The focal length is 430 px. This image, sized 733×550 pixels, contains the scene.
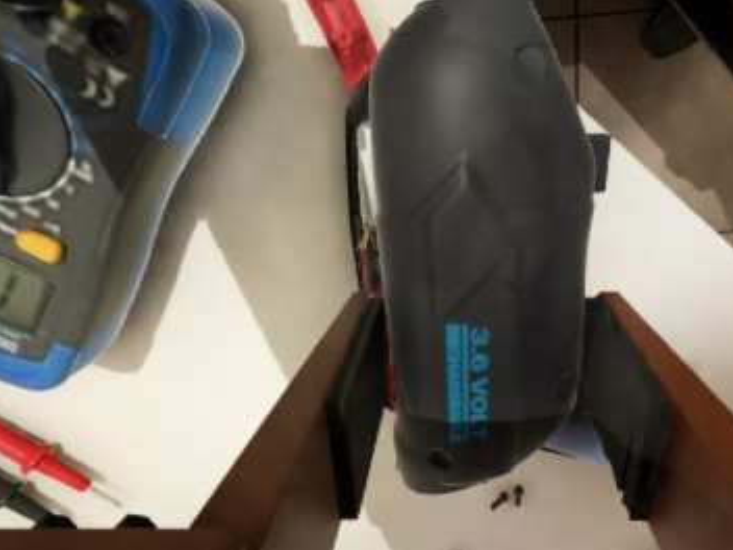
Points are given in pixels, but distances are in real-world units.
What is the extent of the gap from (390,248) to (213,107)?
0.092m

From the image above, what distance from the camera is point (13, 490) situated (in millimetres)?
243

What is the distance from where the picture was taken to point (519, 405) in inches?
3.43

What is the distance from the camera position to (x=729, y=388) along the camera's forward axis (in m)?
0.162

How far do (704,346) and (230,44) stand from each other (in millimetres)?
207

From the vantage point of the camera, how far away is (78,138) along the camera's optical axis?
0.135 m

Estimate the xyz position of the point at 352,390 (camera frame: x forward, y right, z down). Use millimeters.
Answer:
(74, -1, 18)

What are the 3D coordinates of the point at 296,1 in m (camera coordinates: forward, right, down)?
(0.136, -0.020, -0.086)

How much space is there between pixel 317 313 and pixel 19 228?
92 mm

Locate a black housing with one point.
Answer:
(457, 69)

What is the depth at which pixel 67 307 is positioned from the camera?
161 millimetres

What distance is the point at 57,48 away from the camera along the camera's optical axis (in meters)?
0.126

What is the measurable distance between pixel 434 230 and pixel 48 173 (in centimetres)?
11.9

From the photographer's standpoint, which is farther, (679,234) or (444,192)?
(679,234)

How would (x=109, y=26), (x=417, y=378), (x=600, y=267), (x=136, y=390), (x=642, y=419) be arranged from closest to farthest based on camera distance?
(x=642, y=419) → (x=417, y=378) → (x=109, y=26) → (x=600, y=267) → (x=136, y=390)

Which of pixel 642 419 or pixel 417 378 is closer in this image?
pixel 642 419

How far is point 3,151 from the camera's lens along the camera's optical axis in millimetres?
139

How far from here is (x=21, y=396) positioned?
22.8 centimetres

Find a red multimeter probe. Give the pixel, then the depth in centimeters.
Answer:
(30,457), 22.8 centimeters
